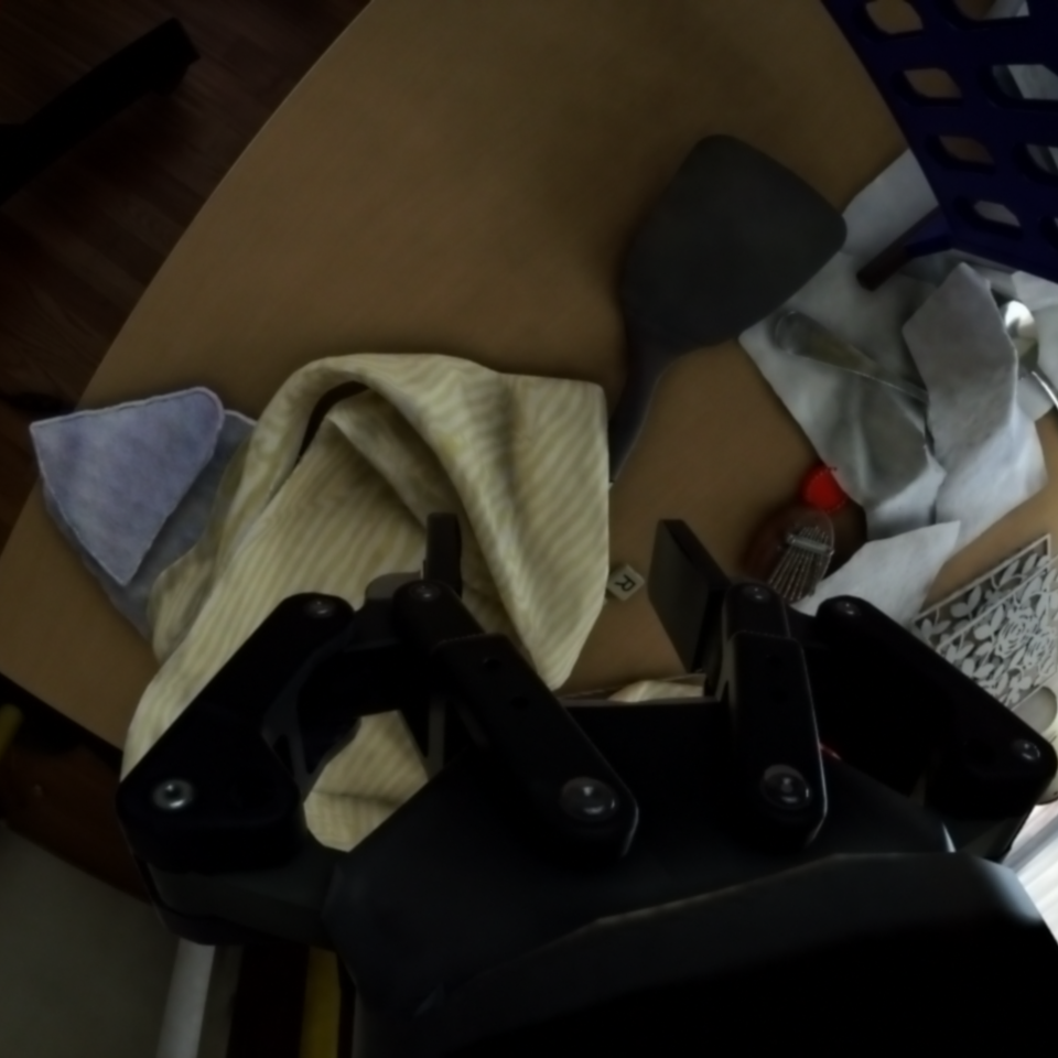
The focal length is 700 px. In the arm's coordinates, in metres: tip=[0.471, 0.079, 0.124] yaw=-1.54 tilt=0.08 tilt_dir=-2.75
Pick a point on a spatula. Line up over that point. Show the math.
Spatula: at (730, 220)
Spot straight below the gripper: (484, 352)
Gap right in the image ~ 0.109 m
Gap up in the image ~ 0.080 m
Image right, in the arm's axes = (cos(yaw), sin(yaw)) = (cos(-1.54), sin(-1.54)) = (0.031, -1.000)
Image up, in the arm's axes = (-sin(yaw), cos(yaw)) = (1.000, 0.031)
Move = gap right * image right + gap up * image up = 0.109 * (0.031, -1.000) + 0.080 * (1.000, 0.031) = (0.083, -0.107) m
New position = tip + move = (0.471, 0.079) + (0.083, -0.107) = (0.554, -0.028) m
Length of the move = sqrt(0.083**2 + (-0.107)**2) = 0.135 m
Lined up before moving (within 0.02 m)? 0.135 >= 0.02, so no
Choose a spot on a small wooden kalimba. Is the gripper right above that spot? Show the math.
Small wooden kalimba: at (783, 542)
Spot straight below the gripper: (484, 352)
Gap right in the image ~ 0.183 m
Gap up in the image ~ -0.099 m
Image right, in the arm's axes = (cos(yaw), sin(yaw)) = (cos(-1.54), sin(-1.54)) = (0.031, -1.000)
Image up, in the arm's axes = (-sin(yaw), cos(yaw)) = (1.000, 0.031)
Move = gap right * image right + gap up * image up = 0.183 * (0.031, -1.000) + (-0.099) * (1.000, 0.031) = (-0.093, -0.186) m
New position = tip + move = (0.471, 0.079) + (-0.093, -0.186) = (0.378, -0.107) m
Length of the move = sqrt((-0.093)**2 + (-0.186)**2) = 0.208 m
Lined up (within 0.02 m)? 0.208 >= 0.02, so no
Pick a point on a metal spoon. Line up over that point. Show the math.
Metal spoon: at (1025, 327)
Spot straight below the gripper: (484, 352)
Gap right in the image ~ 0.353 m
Gap up in the image ~ 0.052 m
Image right, in the arm's axes = (cos(yaw), sin(yaw)) = (cos(-1.54), sin(-1.54)) = (0.031, -1.000)
Image up, in the arm's axes = (-sin(yaw), cos(yaw)) = (1.000, 0.031)
Move = gap right * image right + gap up * image up = 0.353 * (0.031, -1.000) + 0.052 * (1.000, 0.031) = (0.063, -0.351) m
New position = tip + move = (0.471, 0.079) + (0.063, -0.351) = (0.534, -0.272) m
Length of the move = sqrt(0.063**2 + (-0.351)**2) = 0.357 m
Lined up before moving (within 0.02 m)? 0.357 >= 0.02, so no
